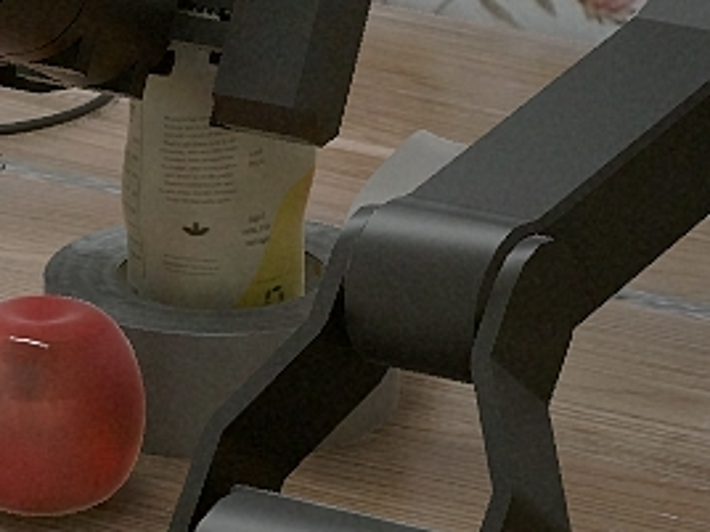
### Estimate depth: pixel (388,210).
A) 1.55 m B) 2.38 m
A

### I'm wondering how far the red apple seen at (35,408) is from pixel (454,390).
A) 0.12 m B) 0.22 m
B

### Depth of the red apple seen at (35,408) from the viewer?
A) 2.36 m B) 4.92 m
A

### I'd like the distance from the camera to pixel (454,390).
A) 1.28 m B) 4.90 m C) 2.51 m
C

### So how far away from us is pixel (494,244) in this picture?
A) 0.72 m B) 1.53 m C) 0.34 m D) 0.16 m
B

### Is pixel (541,250) less than 1 m away from where the picture was taken?
A) No B) Yes
A

### Find the real distance, not the image one, between pixel (388,210) and pixel (541,250).
A) 0.06 m B) 0.04 m
B

### pixel (388,19) further from lens than pixel (353,435)
A) No B) Yes
B

